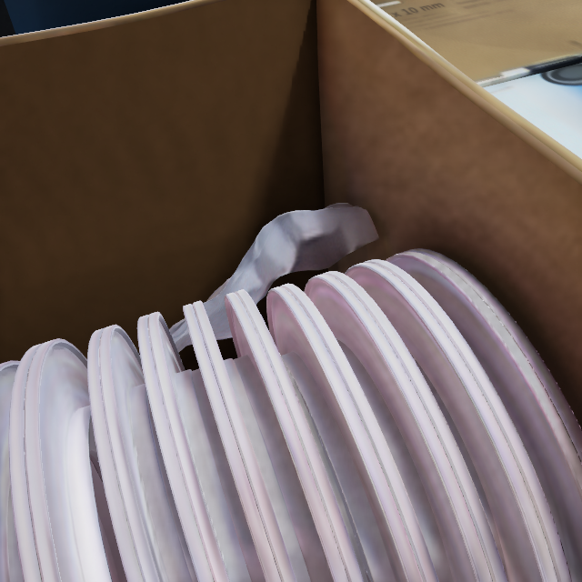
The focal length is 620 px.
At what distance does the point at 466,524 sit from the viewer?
0.606ft

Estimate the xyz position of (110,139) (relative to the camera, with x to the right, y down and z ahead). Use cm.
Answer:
(-10.1, -8.4, 34.4)

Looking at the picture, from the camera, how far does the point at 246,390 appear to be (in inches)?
9.94

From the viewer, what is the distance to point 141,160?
361 mm

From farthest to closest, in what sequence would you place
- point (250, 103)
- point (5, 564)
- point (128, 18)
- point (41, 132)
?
point (250, 103), point (41, 132), point (128, 18), point (5, 564)

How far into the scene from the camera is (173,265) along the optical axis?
0.428m

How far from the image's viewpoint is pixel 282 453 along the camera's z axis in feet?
0.758

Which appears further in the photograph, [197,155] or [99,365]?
[197,155]

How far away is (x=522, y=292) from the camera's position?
21.6 centimetres

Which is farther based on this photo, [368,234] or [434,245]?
[368,234]

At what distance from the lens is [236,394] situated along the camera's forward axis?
25.1 centimetres

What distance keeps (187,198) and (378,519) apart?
0.248 meters

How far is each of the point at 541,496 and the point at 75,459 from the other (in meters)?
0.153

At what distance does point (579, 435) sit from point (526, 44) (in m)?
0.261

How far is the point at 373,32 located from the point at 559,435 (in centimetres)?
18.4

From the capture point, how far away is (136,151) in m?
0.355

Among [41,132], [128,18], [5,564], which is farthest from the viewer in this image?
[41,132]

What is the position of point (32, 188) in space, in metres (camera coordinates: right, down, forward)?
(-0.148, -0.058, 0.352)

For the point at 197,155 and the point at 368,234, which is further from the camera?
the point at 197,155

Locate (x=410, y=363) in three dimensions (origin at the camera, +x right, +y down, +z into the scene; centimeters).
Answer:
(4.0, 2.4, 20.5)

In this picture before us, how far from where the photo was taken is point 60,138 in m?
0.334

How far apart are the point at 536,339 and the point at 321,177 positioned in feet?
0.717

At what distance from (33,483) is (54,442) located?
0.105ft
